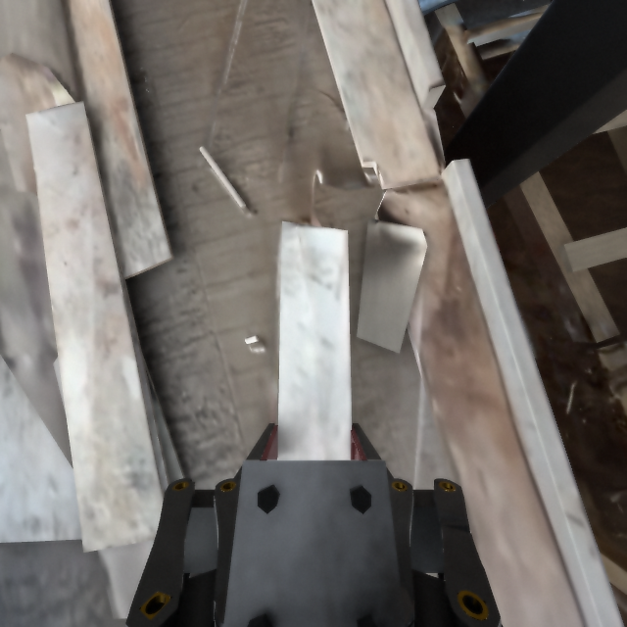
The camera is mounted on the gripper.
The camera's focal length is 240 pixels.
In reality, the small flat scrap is 43 millimetres wide.
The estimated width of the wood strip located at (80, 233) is 60 millimetres.
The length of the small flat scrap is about 102 millimetres.
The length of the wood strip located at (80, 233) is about 362 millimetres.
